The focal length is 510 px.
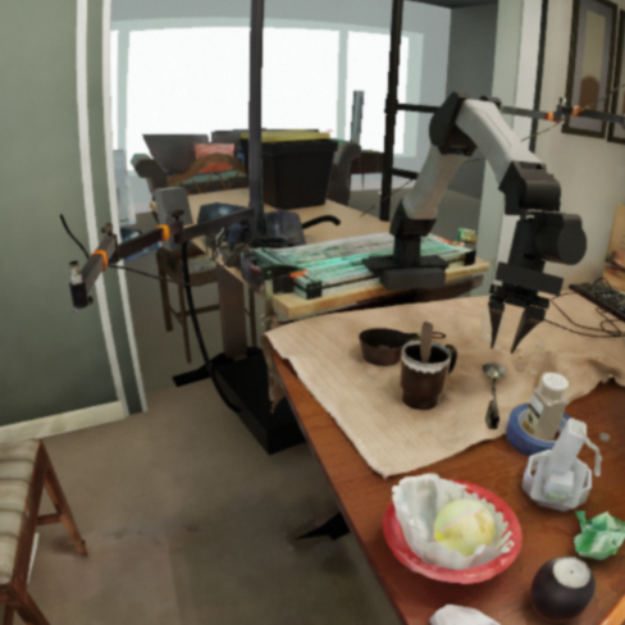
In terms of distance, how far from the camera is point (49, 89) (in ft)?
4.767

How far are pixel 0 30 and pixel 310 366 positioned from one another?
4.994 ft

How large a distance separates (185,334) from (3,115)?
50.88 inches

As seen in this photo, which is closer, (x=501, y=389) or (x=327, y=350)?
(x=501, y=389)

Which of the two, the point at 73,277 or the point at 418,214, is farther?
the point at 418,214

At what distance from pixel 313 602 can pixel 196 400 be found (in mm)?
1113

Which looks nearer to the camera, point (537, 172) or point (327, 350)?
point (537, 172)

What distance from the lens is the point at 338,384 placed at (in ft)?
2.685

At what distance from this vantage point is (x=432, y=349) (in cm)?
77.7

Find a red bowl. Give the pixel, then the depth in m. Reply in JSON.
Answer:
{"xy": [411, 562], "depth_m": 0.443}

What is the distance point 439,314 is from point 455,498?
0.611m

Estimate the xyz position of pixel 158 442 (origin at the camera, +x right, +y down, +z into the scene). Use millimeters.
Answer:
(-604, 491, 1871)

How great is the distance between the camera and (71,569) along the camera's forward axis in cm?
129.2

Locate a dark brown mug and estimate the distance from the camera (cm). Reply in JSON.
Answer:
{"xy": [432, 383], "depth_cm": 72.7}

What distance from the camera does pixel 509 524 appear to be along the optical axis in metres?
0.483

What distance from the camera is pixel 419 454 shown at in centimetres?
65.7

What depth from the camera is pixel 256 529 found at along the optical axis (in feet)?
4.846

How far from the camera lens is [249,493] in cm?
162.5

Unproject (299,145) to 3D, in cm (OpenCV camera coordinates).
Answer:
(-5.4, -56.8, 167.7)
